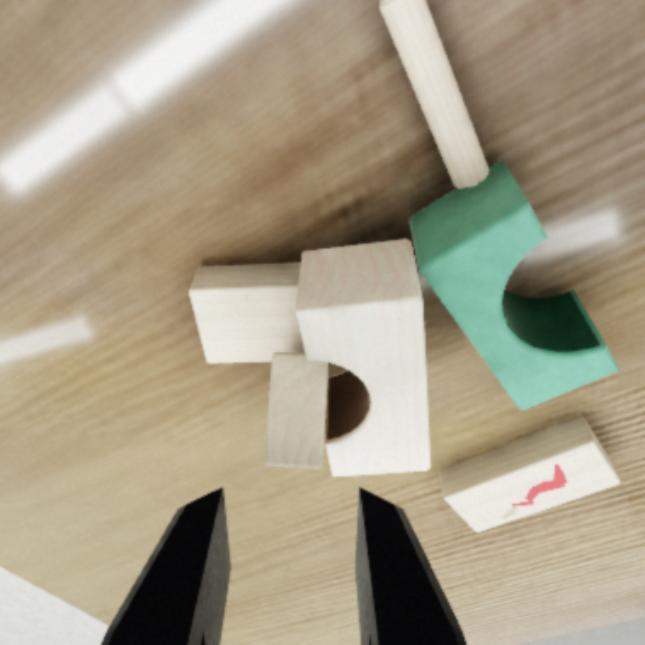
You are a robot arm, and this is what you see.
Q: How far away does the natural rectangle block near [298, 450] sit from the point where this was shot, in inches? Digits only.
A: 5.2
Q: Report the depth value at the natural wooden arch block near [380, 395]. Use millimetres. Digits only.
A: 139
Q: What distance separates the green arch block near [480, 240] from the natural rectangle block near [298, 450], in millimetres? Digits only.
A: 65
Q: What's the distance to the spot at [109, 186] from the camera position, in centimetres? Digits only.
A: 15.4
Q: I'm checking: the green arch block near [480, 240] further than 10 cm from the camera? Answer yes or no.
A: yes
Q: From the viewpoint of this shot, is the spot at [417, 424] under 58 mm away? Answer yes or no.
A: no
